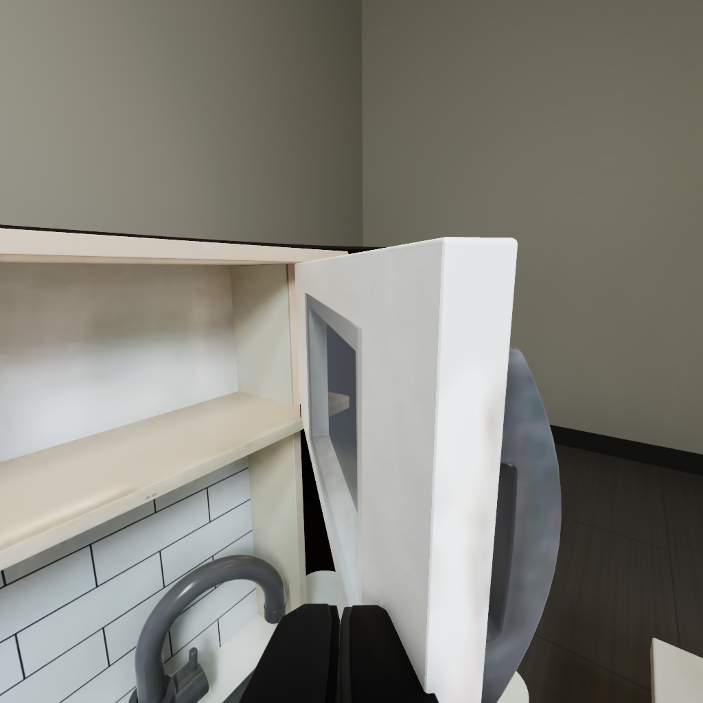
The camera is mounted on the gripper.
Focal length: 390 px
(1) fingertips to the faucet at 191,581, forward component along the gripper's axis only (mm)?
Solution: 220 millimeters
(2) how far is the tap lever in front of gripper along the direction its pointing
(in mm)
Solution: 236 millimeters
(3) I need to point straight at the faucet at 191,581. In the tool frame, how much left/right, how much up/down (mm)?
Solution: 126 millimeters to the left, 136 millimeters down
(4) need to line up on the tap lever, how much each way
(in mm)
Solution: 127 millimeters to the left, 242 millimeters down
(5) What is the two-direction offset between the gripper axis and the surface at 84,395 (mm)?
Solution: 192 millimeters to the left, 19 millimeters up
